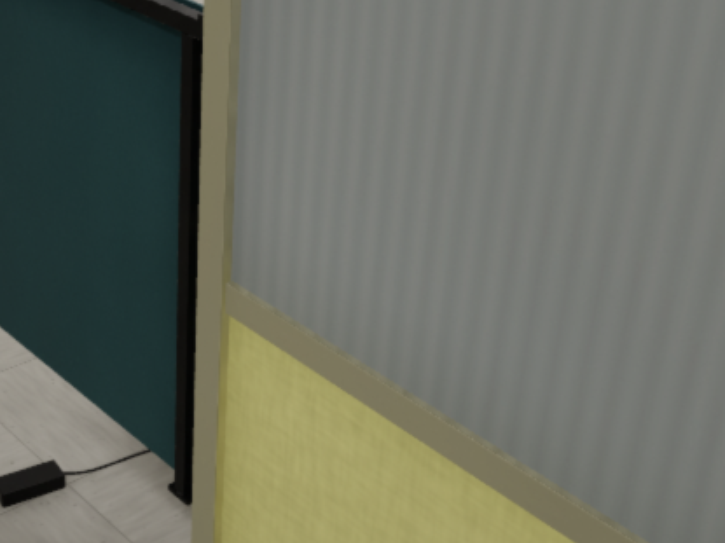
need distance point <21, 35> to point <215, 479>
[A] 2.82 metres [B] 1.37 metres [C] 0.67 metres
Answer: C
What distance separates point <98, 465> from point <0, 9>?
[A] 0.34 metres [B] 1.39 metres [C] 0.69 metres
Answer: B
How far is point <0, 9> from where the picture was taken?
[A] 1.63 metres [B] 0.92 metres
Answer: A
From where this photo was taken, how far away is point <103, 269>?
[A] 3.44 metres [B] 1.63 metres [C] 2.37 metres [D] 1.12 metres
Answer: B
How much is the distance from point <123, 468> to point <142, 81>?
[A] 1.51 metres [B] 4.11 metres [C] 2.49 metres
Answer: A
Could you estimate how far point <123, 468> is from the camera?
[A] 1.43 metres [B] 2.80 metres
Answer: B
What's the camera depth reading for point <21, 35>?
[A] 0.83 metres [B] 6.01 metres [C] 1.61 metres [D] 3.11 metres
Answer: C
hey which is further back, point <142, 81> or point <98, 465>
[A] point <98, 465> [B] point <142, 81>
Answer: A
